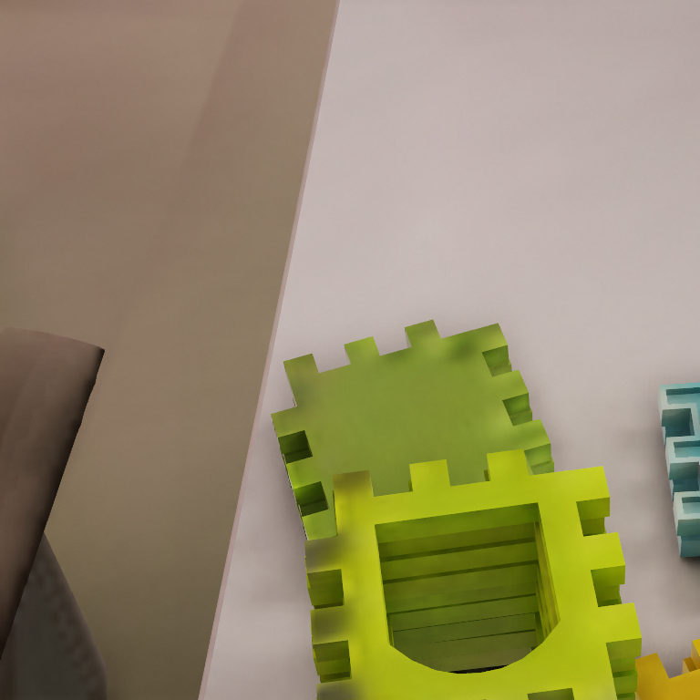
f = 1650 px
<question>I want the one farther from the camera, point (342, 646) or point (445, 284).</question>
<answer>point (445, 284)</answer>
<question>I want the one farther from the camera, point (347, 230) or the lime tile located at (392, 590).</question>
<answer>point (347, 230)</answer>
<question>I want the one farther from the camera, point (437, 549) or point (560, 447).</question>
<answer>point (560, 447)</answer>
<question>I want the one farther from the camera, point (74, 112) or point (664, 215).</question>
<answer>point (74, 112)</answer>
